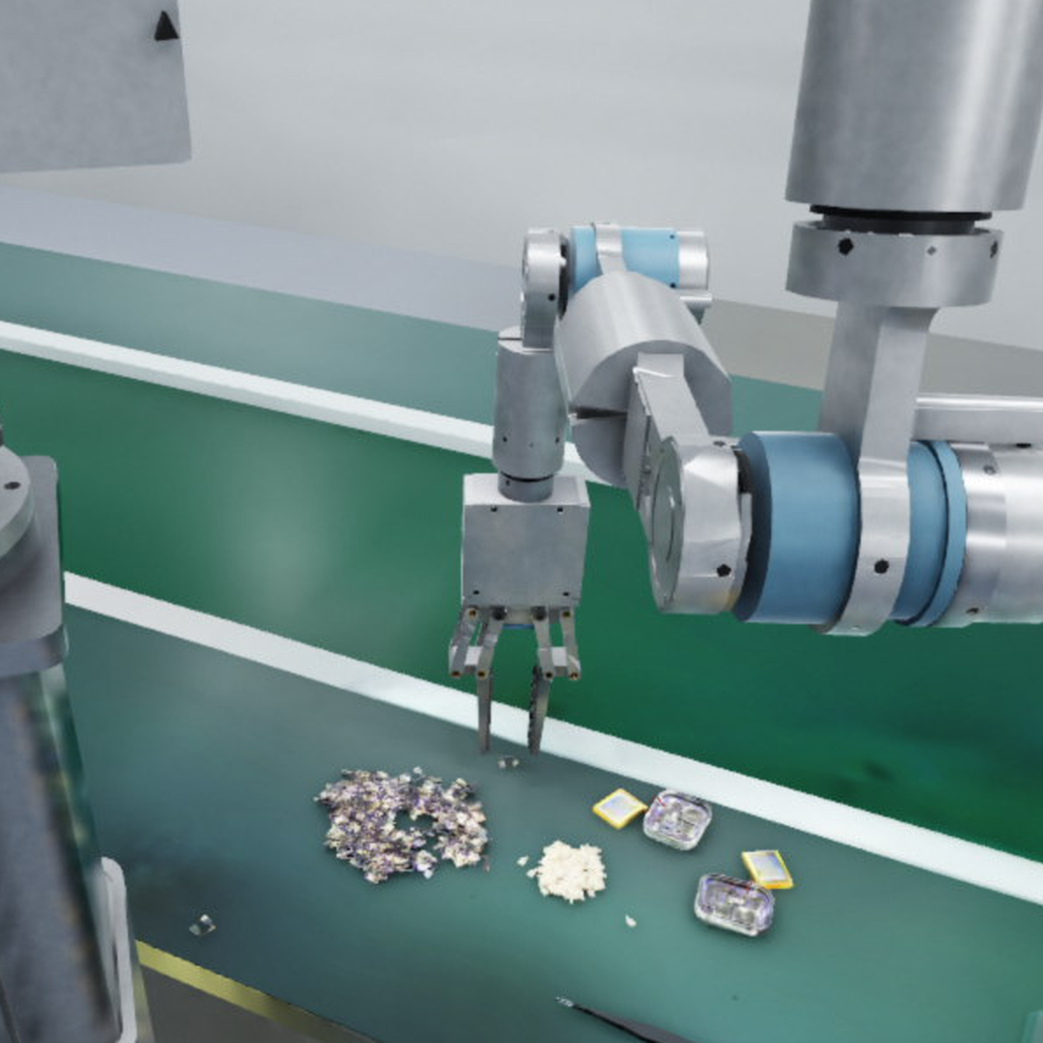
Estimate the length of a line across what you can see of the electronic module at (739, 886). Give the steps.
Actual span ≈ 4.7 cm
Edge pixels: (703, 877), (773, 895)
Span in pixels = sqrt((773 - 703)^2 + (895 - 877)^2) = 72 px
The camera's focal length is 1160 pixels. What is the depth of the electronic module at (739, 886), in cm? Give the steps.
Distance = focal length * actual span / span in pixels = 1160 * 4.7 / 72 = 75.7 cm
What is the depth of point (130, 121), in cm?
31.3
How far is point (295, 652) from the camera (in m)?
1.031
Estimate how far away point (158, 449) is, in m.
1.406
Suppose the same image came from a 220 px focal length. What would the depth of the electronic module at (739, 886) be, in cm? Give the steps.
Distance = focal length * actual span / span in pixels = 220 * 4.7 / 72 = 14.4 cm
